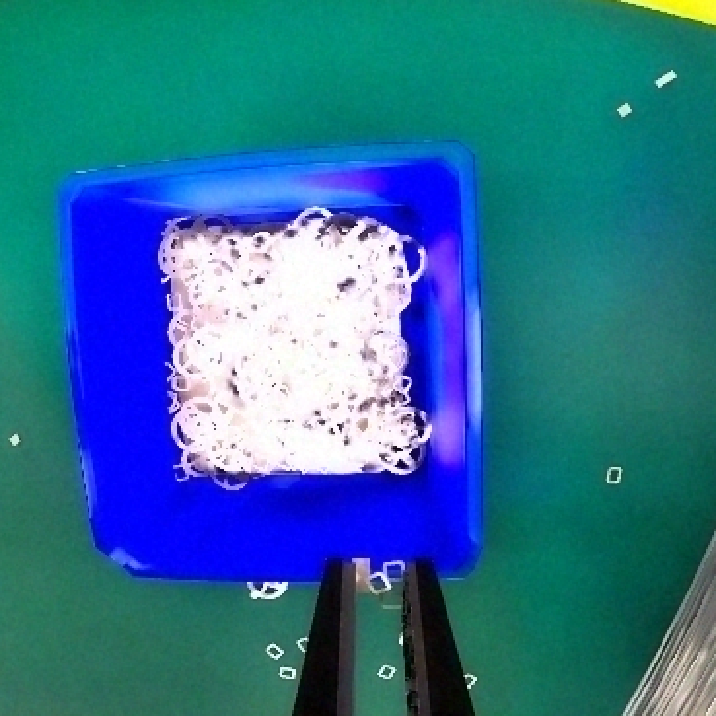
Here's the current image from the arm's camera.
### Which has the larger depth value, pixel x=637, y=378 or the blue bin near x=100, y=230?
Pixel x=637, y=378.

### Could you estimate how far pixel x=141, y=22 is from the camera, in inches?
8.6 inches.

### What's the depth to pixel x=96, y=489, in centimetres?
17.9 centimetres.

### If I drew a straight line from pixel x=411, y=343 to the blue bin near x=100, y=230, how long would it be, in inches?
4.4 inches.

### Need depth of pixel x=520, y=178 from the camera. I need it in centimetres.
21.9 centimetres.

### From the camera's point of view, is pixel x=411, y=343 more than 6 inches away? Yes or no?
Yes.

